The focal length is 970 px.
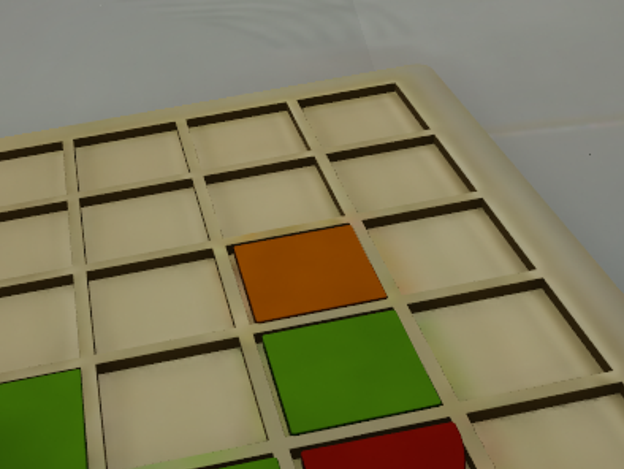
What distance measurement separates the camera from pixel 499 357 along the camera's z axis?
0.573ft

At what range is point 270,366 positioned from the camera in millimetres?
173

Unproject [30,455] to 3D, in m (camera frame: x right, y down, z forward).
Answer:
(-0.046, 0.036, 0.156)

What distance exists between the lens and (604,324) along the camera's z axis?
177 millimetres

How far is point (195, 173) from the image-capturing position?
228 mm

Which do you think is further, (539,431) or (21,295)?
(21,295)

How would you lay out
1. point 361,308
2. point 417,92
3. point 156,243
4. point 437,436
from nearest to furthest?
1. point 437,436
2. point 361,308
3. point 156,243
4. point 417,92

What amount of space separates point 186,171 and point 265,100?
0.115 feet

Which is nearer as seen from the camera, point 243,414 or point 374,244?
point 243,414

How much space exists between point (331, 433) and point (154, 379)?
0.119ft

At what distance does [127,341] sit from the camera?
183 mm

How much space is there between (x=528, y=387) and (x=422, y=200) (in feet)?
0.199

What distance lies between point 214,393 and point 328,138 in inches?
3.59

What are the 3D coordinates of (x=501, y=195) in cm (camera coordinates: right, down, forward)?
(4.1, -0.8, 21.2)

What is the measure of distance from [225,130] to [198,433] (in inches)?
4.15

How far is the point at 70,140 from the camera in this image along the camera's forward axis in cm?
24.5

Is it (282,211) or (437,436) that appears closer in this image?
(437,436)

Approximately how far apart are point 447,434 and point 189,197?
0.307ft

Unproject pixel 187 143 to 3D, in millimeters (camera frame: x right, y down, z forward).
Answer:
(-31, -23, 240)

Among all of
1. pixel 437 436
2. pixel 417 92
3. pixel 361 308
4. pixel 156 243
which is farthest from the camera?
pixel 417 92

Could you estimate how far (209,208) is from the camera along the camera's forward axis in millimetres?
215

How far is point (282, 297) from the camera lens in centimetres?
18.7

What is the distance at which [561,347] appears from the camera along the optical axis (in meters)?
0.176
